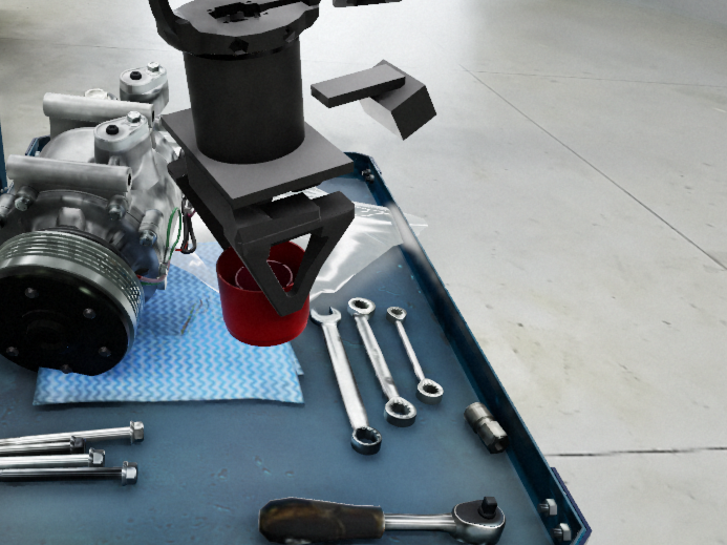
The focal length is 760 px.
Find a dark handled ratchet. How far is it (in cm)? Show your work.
Location: (340, 518)
Edges: (258, 521), (505, 521)
Span in the image = 505 − 258 = 247 px
Physical span ≈ 14.2 cm
Depth = focal length × physical span / span in the image = 760 × 14.2 / 247 = 43.7 cm
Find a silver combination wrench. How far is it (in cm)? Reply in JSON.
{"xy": [365, 448], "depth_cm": 49.4}
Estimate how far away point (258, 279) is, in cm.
40.3
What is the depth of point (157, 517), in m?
0.43
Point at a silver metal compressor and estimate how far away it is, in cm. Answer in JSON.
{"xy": [33, 297], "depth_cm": 47.0}
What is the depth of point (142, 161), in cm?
53.3
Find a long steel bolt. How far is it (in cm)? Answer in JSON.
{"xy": [81, 448], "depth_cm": 46.0}
